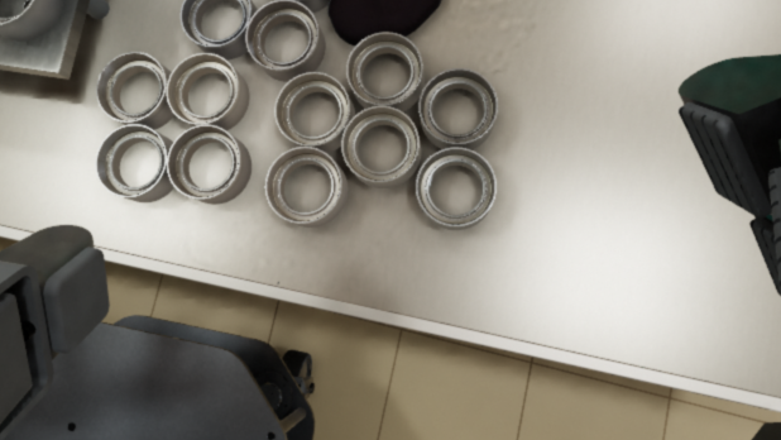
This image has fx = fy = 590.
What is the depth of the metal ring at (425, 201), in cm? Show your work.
Physical span ≈ 7.3 cm
Edge pixels: (456, 146), (456, 230)
Apparent span = 230 - 146 = 84 px
Depth = focal length · physical span / apparent span = 590 · 7.3 / 84 = 51.3 cm
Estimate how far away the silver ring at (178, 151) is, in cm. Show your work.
Physical span ≈ 7.6 cm
Edge pixels: (174, 142), (243, 188)
Apparent span = √((243 - 174)² + (188 - 142)²) = 83 px
Depth = focal length · physical span / apparent span = 590 · 7.6 / 83 = 54.0 cm
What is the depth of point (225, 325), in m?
1.347
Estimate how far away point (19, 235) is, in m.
0.569
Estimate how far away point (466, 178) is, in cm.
54.4
